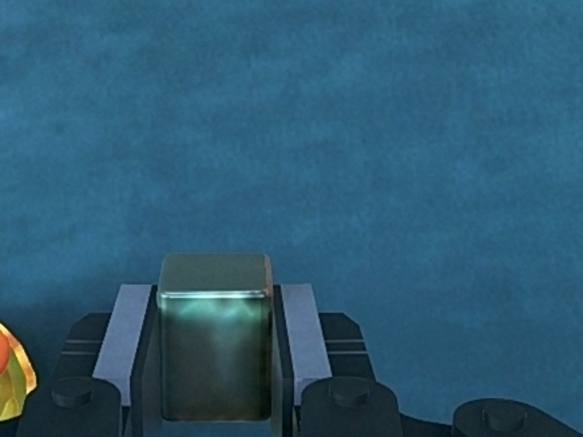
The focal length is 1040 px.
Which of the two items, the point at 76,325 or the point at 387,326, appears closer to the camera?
the point at 76,325

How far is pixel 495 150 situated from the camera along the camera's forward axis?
266 mm

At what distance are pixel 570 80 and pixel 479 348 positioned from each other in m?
0.074

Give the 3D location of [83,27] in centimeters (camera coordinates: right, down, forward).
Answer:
(-5.4, -5.0, 27.1)

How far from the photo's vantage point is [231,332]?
16.1 cm

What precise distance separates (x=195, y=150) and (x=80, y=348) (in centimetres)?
11.5

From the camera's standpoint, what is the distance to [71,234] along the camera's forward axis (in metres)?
0.256

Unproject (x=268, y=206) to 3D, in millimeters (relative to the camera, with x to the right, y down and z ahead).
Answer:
(-6, -3, 260)

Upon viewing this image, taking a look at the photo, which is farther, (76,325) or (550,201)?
(550,201)

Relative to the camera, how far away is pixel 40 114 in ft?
0.866

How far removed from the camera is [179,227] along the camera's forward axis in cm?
25.7

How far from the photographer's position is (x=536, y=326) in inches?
10.01

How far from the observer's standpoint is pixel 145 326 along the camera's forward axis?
15.2 cm

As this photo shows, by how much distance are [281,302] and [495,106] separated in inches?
4.98

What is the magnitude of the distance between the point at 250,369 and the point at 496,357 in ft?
0.345

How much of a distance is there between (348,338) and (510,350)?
10.4 cm

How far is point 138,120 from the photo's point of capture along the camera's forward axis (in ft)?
0.867

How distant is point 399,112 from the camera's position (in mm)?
268

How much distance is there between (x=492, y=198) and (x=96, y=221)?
0.098 m

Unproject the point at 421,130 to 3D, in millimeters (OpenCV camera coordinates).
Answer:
(33, -22, 267)
